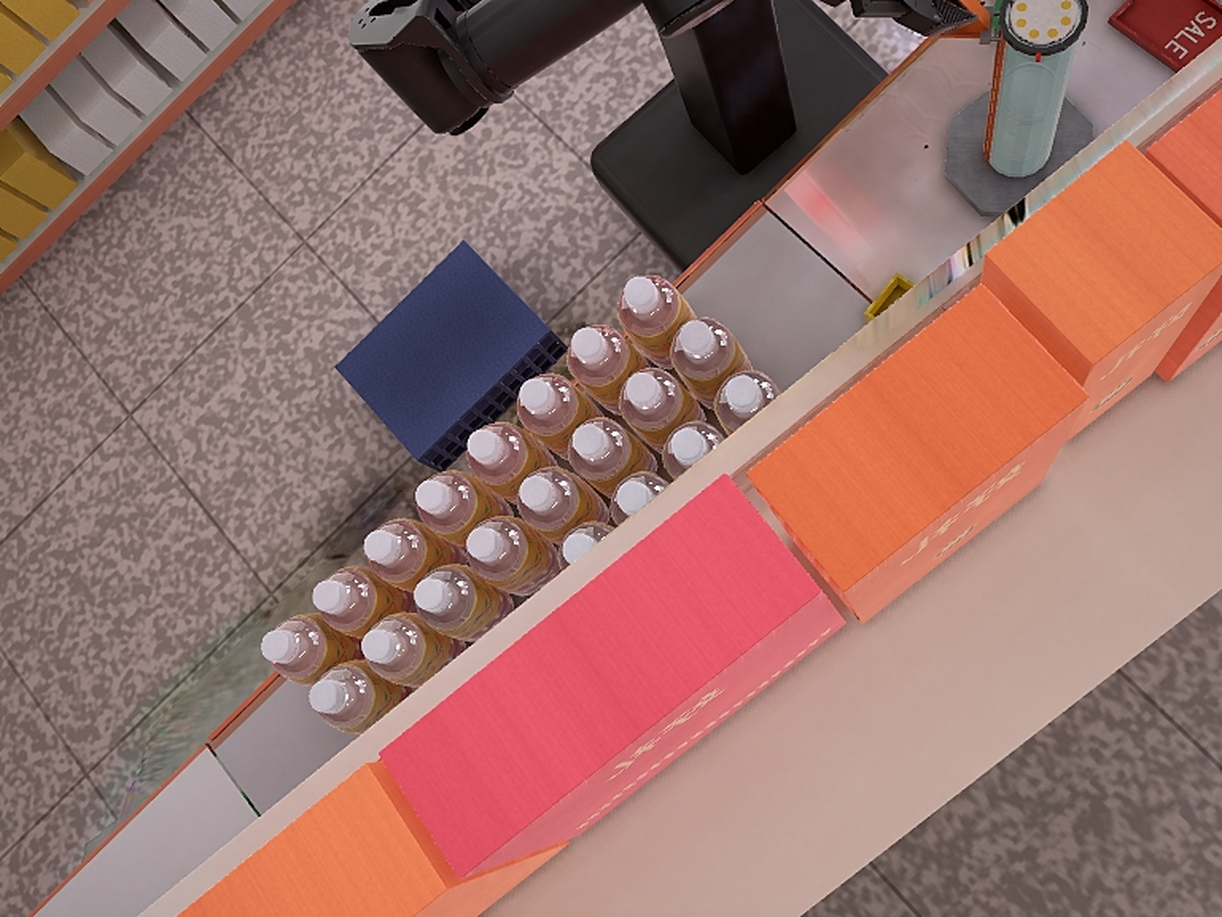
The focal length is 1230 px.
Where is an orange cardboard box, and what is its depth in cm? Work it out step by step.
Position in the image: (901, 468)
Edge pixels: (802, 551), (1048, 352)
Size in pixels = sqrt((1048 - 802)^2 + (551 - 352)^2) = 316 px
True size: about 21.8 cm
Distance from the camera = focal length * true size / size in pixels = 1230 * 21.8 / 316 = 84.9 cm
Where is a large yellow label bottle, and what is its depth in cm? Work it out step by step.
Position in the image: (611, 457)
Edge pixels: (588, 482), (631, 433)
Size in pixels = sqrt((631 - 588)^2 + (482 - 433)^2) = 65 px
True size: about 7.1 cm
Distance from the camera = focal length * true size / size in pixels = 1230 * 7.1 / 65 = 134.4 cm
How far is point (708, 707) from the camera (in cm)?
99.4
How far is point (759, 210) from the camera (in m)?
1.475
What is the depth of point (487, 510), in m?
1.380
